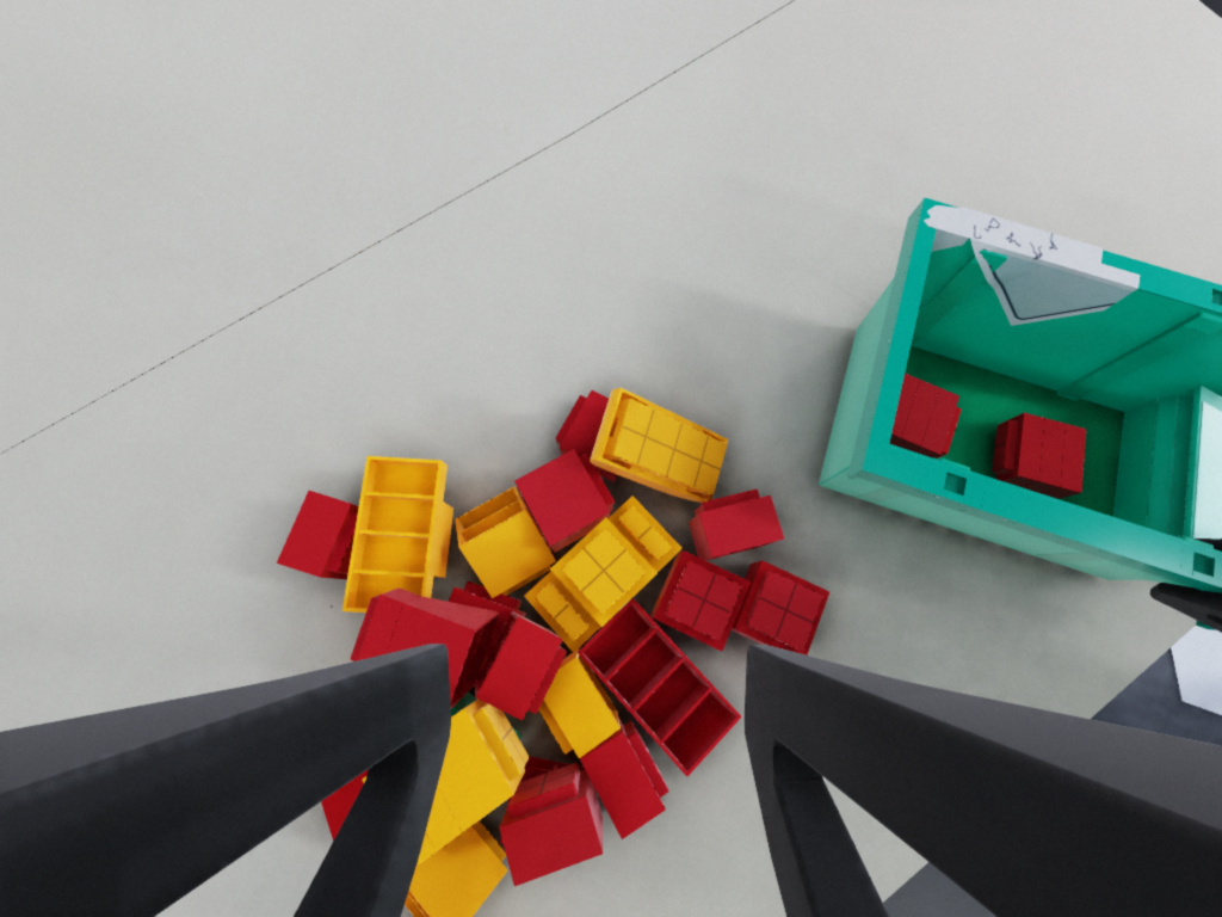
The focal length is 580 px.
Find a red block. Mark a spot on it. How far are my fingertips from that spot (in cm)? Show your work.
Where the fingertips would meet: pixel (597, 686), depth: about 8.6 cm
Red block: pixel (539, 810), depth: about 20.5 cm
Forward = object depth - fingertip depth = 20.5 - 8.6 = 11.9 cm
Right of the fingertips: about -2.3 cm
Down from the fingertips: about 9.0 cm
Distance = sqrt(forward^2 + right^2 + down^2) = sqrt(11.9^2 + (-2.3)^2 + 9.0^2) = 15.1 cm
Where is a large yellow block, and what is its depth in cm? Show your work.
Pixel: (630, 439)
Edge pixels: (646, 485), (673, 413)
Size in pixels = sqrt((673 - 646)^2 + (485 - 413)^2) = 77 px
Actual size: about 3.4 cm
Depth = focal length * actual size / size in pixels = 580 * 3.4 / 77 = 25.6 cm
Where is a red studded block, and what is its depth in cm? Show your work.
Pixel: (687, 604)
Edge pixels: (664, 583), (736, 616)
Size in pixels = sqrt((736 - 664)^2 + (616 - 583)^2) = 79 px
Actual size: about 3.3 cm
Depth = focal length * actual size / size in pixels = 580 * 3.3 / 79 = 24.2 cm
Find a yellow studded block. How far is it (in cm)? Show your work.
Pixel: (569, 590)
Edge pixels: (547, 623), (657, 521)
Size in pixels = sqrt((657 - 547)^2 + (623 - 521)^2) = 150 px
Actual size: about 6.4 cm
Depth = focal length * actual size / size in pixels = 580 * 6.4 / 150 = 24.7 cm
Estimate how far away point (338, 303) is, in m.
0.300
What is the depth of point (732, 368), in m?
0.296
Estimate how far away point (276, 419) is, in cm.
28.5
